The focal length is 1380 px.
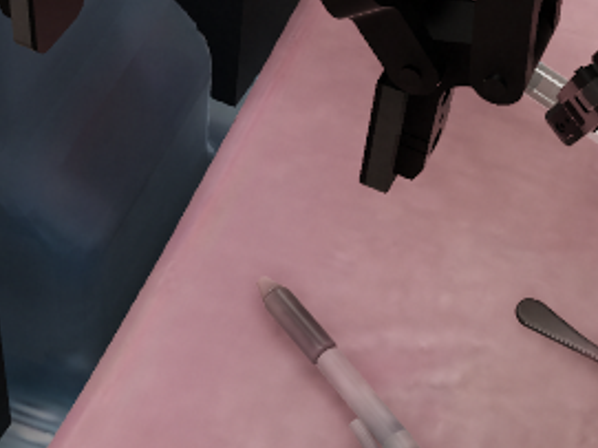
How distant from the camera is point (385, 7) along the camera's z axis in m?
0.28

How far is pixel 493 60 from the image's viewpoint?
278mm

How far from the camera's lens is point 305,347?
0.68 m

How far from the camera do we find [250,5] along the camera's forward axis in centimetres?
116.5

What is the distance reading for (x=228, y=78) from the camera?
121.9 centimetres

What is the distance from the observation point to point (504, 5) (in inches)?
10.48

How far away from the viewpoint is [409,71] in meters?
0.29

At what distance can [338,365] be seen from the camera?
2.185 ft

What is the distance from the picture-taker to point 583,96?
2.028ft
